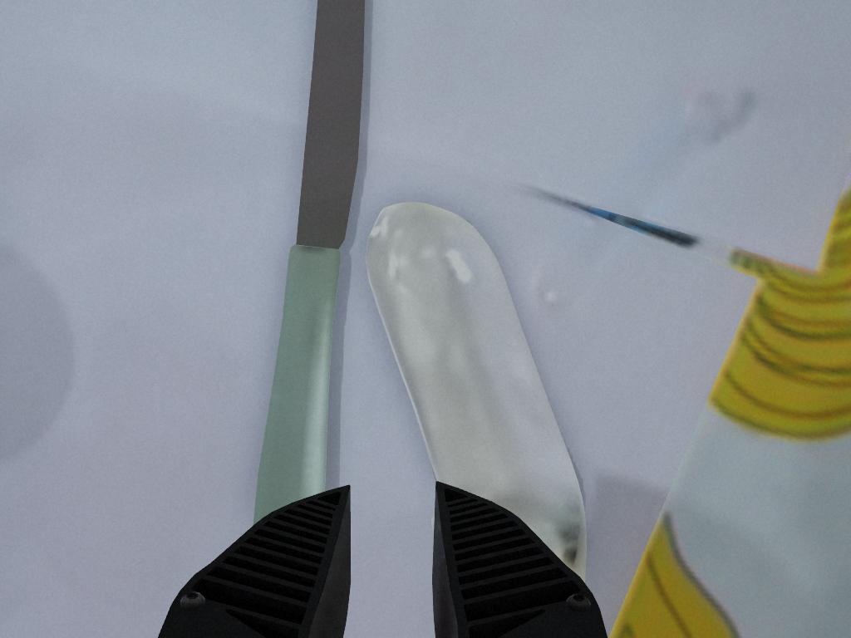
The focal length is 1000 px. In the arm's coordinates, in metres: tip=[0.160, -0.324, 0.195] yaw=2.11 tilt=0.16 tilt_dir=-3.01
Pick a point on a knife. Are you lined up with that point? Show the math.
Knife: at (301, 472)
Going straight down, the gripper lands at: (381, 414)
Offset right in the image ≈ -0.023 m
Offset up in the image ≈ -0.014 m
Image right, in the arm's axes = (cos(yaw), sin(yaw)) = (cos(2.11), sin(2.11)) = (-0.513, 0.858)
Image up, in the arm's axes = (-sin(yaw), cos(yaw)) = (-0.858, -0.513)
Move = offset right × image right + offset up × image up = -0.023 × (-0.513, 0.858) + (-0.014) × (-0.858, -0.513) = (0.024, -0.013) m
Target = tip + move = (0.160, -0.324) + (0.024, -0.013) = (0.184, -0.337) m
Length of the move = √(0.024² + (-0.013)²) = 0.027 m
Lined up (within 0.02 m)? 0.027 ≥ 0.02, so no
